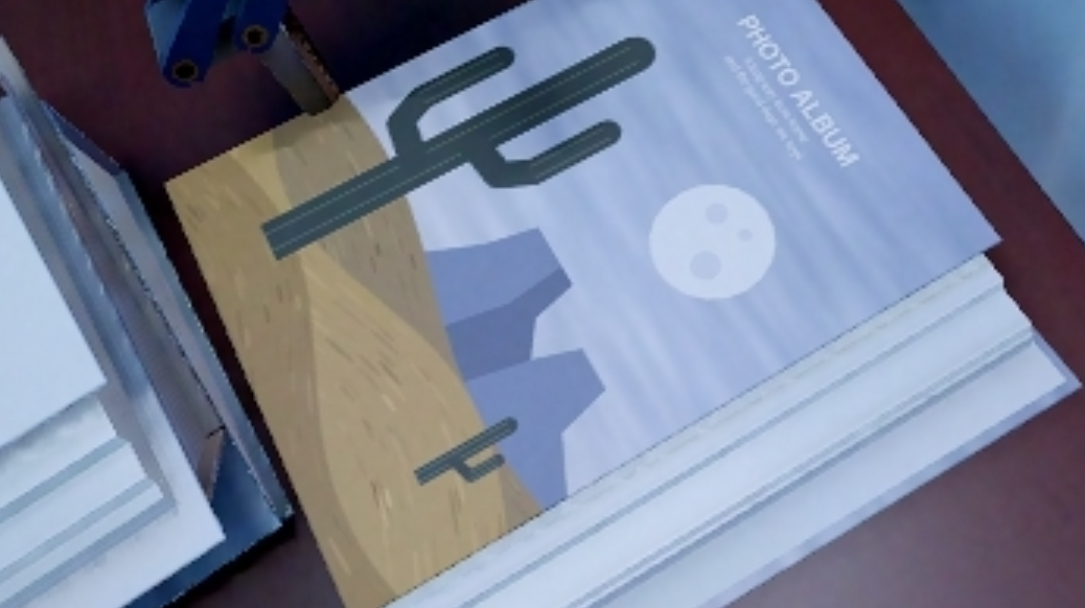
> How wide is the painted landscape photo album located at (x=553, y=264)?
Approx. 17.6cm
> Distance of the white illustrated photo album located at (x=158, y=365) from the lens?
Approx. 25.2cm
